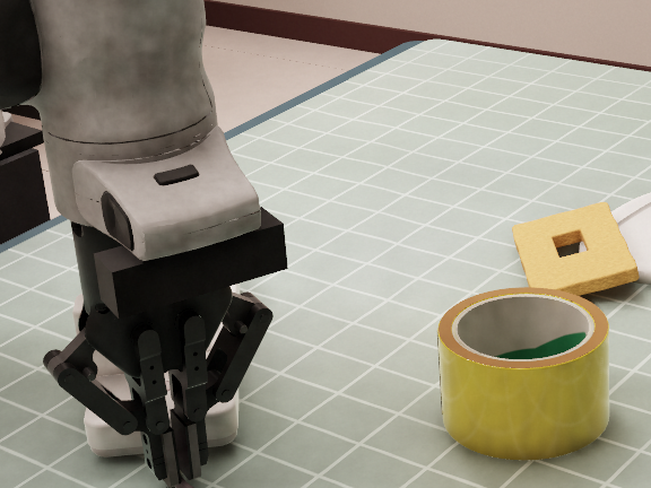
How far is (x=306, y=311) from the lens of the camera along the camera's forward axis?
1.07 m

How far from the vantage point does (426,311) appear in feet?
3.47

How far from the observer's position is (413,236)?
3.828 ft

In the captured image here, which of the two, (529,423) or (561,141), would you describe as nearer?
(529,423)

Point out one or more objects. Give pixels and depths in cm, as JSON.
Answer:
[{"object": "yellow sponge block", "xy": [590, 276], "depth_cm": 104.3}, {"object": "yellow tape roll", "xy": [537, 343], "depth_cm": 94.6}]

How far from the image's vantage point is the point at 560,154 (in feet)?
4.23

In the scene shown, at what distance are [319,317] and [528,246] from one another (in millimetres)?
164

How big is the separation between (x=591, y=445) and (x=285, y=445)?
18.0 cm

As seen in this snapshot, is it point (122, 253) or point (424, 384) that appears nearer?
point (122, 253)

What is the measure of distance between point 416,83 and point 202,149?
73.6cm

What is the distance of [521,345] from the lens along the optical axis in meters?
0.95

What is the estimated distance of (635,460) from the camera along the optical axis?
873 millimetres

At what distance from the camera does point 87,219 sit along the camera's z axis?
0.77m

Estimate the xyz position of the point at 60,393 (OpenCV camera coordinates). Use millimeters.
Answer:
(-170, 96, 996)

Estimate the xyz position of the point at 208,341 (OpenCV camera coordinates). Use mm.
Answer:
(-64, 53, 849)

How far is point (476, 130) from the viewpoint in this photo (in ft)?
4.44

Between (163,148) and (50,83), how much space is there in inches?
2.45

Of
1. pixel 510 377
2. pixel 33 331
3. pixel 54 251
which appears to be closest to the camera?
pixel 510 377
